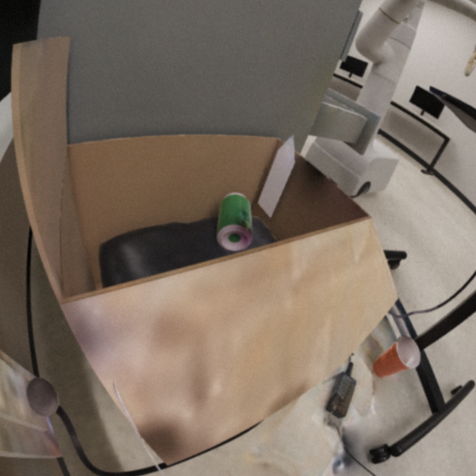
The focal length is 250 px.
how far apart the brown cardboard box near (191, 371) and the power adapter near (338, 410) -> 460 mm
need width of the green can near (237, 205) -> 61 mm
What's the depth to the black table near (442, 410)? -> 401 mm
